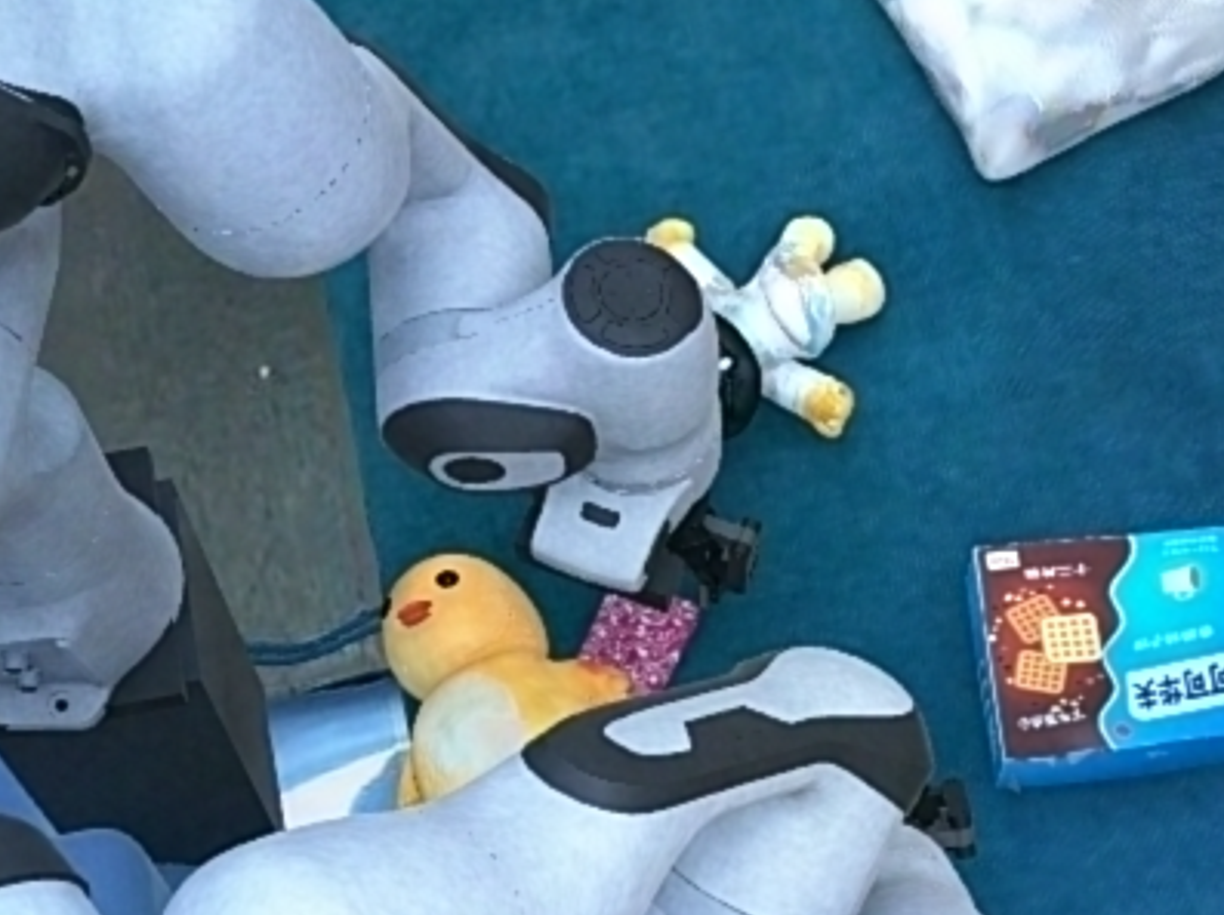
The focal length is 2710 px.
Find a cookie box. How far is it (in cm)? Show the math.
Location: (1182, 666)
Edge pixels: (1100, 536), (1132, 776)
Size in pixels = √((1132 - 1100)² + (776 - 536)²) = 242 px
True size ≈ 15.2 cm
Distance = focal length × true size / size in pixels = 2710 × 15.2 / 242 = 170.2 cm
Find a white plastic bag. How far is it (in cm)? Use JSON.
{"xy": [1142, 26], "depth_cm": 184.9}
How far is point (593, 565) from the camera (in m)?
1.463
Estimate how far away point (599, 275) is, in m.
1.354
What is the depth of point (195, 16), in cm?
107.6
